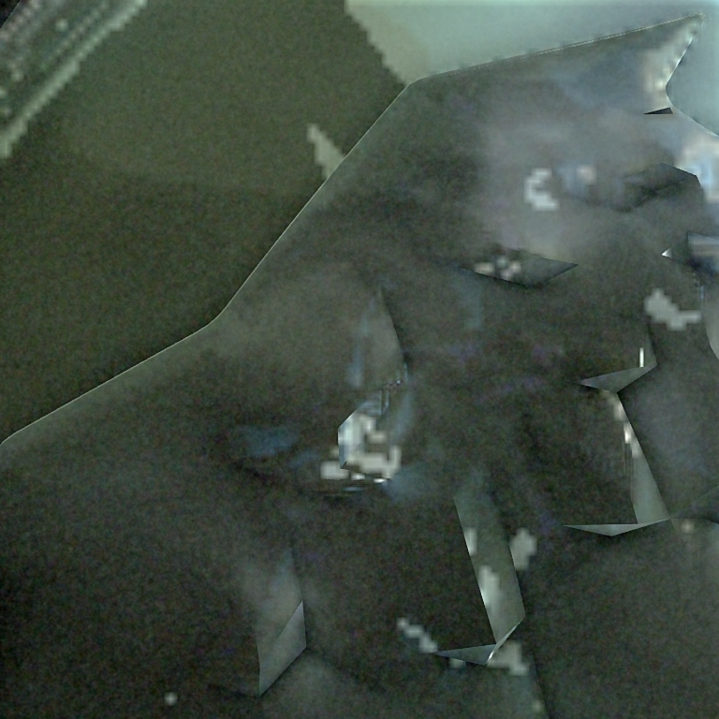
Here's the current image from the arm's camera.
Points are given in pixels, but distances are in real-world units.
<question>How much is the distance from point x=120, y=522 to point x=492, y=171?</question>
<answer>~2.0 in</answer>
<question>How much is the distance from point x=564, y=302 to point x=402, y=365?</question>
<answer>~0.7 in</answer>
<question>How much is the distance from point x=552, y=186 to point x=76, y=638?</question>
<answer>~2.5 in</answer>
